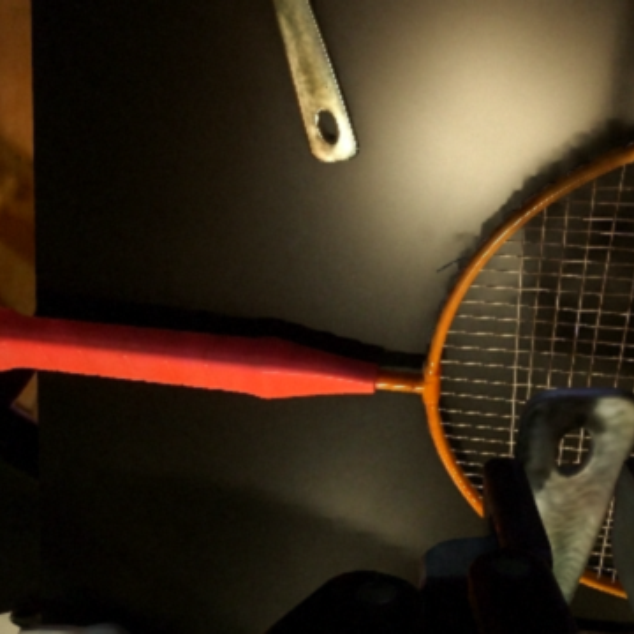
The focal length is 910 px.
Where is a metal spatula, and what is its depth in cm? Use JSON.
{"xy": [323, 80], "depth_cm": 34.5}
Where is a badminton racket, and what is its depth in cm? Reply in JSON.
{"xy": [147, 358], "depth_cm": 42.7}
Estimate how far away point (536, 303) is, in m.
0.387
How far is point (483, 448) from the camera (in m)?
0.461
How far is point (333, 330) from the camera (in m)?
0.428
